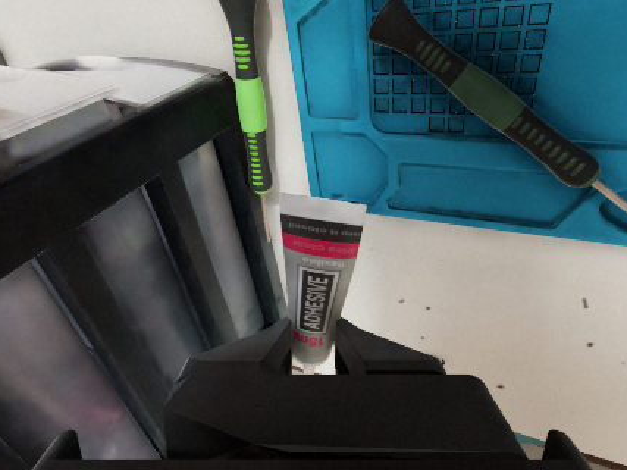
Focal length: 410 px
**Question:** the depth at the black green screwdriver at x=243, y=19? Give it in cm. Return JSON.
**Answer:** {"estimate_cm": 17.4}

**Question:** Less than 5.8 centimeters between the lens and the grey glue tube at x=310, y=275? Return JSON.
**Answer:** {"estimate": false}

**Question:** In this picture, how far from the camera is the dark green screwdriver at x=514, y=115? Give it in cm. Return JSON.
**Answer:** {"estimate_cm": 14.8}

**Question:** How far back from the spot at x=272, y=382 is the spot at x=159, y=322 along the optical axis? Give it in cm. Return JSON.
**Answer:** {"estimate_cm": 11.0}

